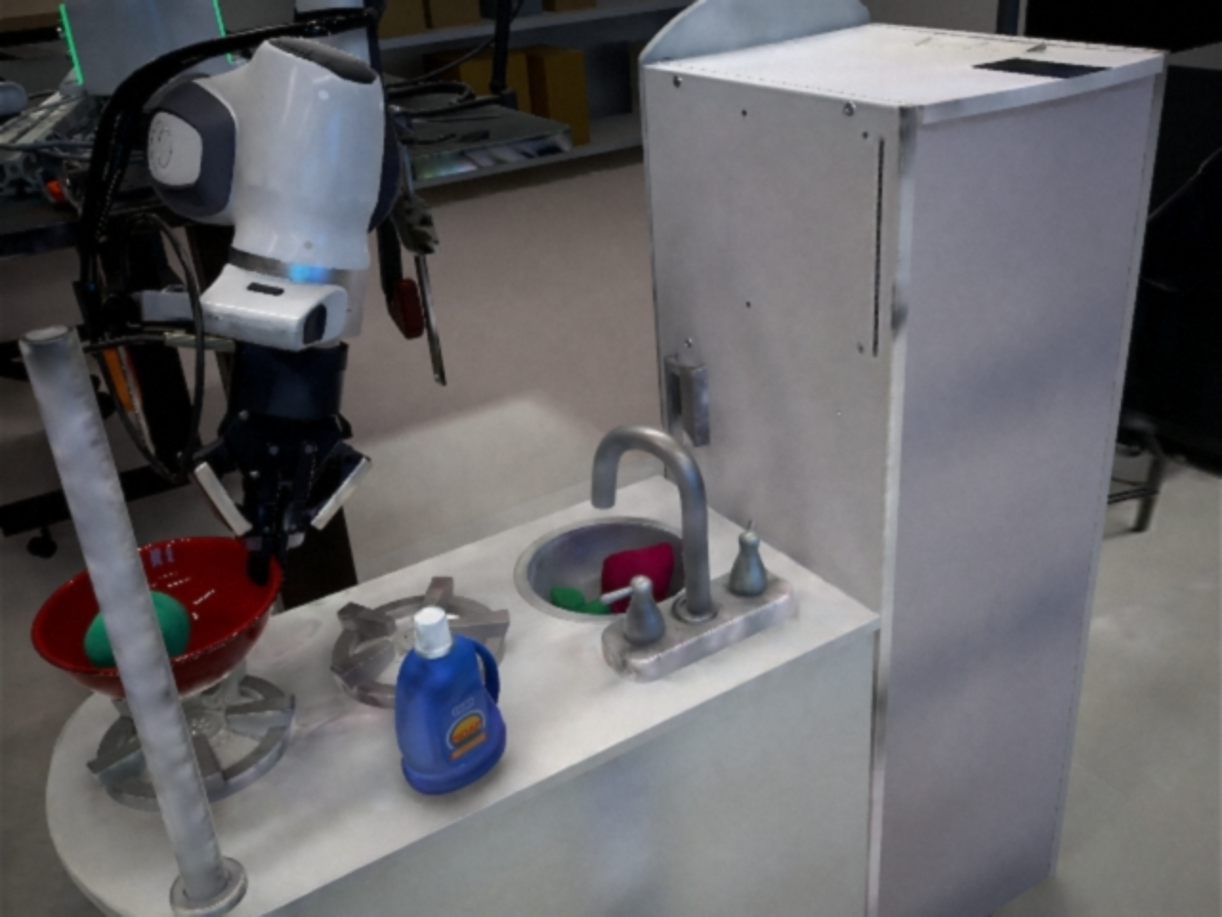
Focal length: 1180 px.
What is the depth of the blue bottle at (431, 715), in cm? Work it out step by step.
Actual size ≈ 6.7 cm
Edge pixels: (395, 720), (498, 707)
Apparent size = √((498 - 395)² + (720 - 707)²) = 104 px
Depth = focal length · actual size / apparent size = 1180 · 6.7 / 104 = 76.0 cm
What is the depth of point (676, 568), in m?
1.034
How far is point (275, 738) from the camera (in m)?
0.807
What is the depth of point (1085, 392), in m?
0.940
